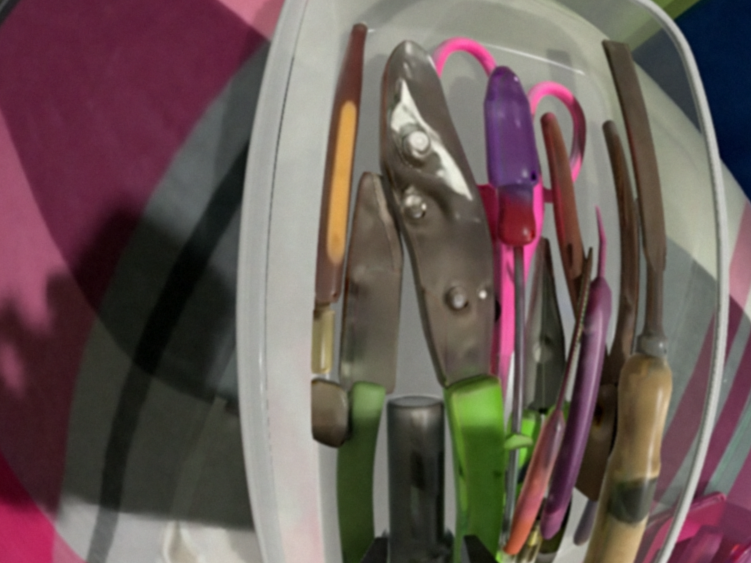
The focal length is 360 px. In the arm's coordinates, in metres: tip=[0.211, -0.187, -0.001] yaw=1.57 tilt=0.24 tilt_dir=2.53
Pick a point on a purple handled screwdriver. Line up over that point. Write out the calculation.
Purple handled screwdriver: at (505, 154)
Spot straight below the gripper: (417, 521)
Gap right in the image ≈ 0.031 m
Gap up in the image ≈ 0.128 m
Image right, in the arm's axes = (cos(yaw), sin(yaw)) = (cos(1.57), sin(1.57)) = (0.001, 1.000)
Image up, in the arm's axes = (-sin(yaw), cos(yaw)) = (-1.000, 0.001)
Move = gap right × image right + gap up × image up = 0.031 × (0.001, 1.000) + 0.128 × (-1.000, 0.001) = (-0.128, 0.031) m
Target = tip + move = (0.211, -0.187) + (-0.128, 0.031) = (0.083, -0.156) m
Distance to move = √((-0.128)² + 0.031²) = 0.132 m
Already lined up (within 0.02 m)? 0.132 ≥ 0.02, so no
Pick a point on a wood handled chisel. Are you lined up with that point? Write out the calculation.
Wood handled chisel: at (635, 474)
Spot straight below the gripper: (417, 521)
Gap right in the image ≈ 0.081 m
Gap up in the image ≈ 0.012 m
Image right, in the arm's axes = (cos(yaw), sin(yaw)) = (cos(1.57), sin(1.57)) = (0.001, 1.000)
Image up, in the arm's axes = (-sin(yaw), cos(yaw)) = (-1.000, 0.001)
Move = gap right × image right + gap up × image up = 0.081 × (0.001, 1.000) + 0.012 × (-1.000, 0.001) = (-0.012, 0.081) m
Target = tip + move = (0.211, -0.187) + (-0.012, 0.081) = (0.199, -0.106) m
Distance to move = √((-0.012)² + 0.081²) = 0.082 m
Lined up (within 0.02 m)? 0.082 ≥ 0.02, so no
